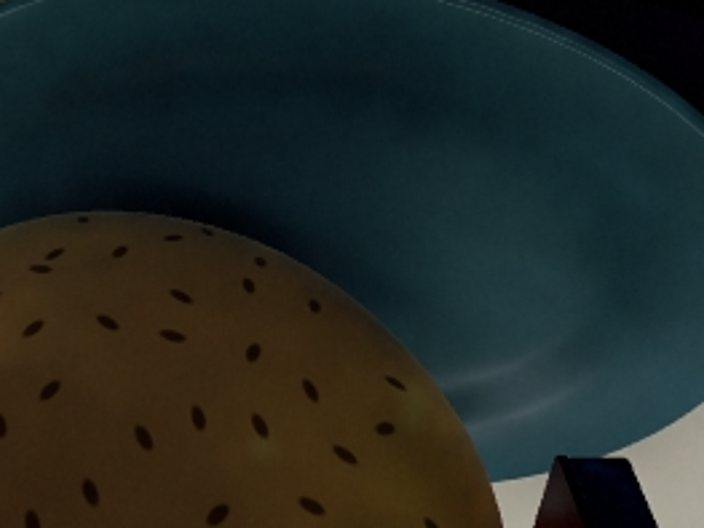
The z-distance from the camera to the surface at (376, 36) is 110 millimeters.
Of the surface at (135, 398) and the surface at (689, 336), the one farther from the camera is the surface at (689, 336).
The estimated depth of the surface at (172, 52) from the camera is 115 millimeters.
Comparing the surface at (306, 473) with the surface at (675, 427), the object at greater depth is the surface at (675, 427).
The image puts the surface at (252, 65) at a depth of 119 millimeters.
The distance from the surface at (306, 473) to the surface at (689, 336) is 58 millimeters.
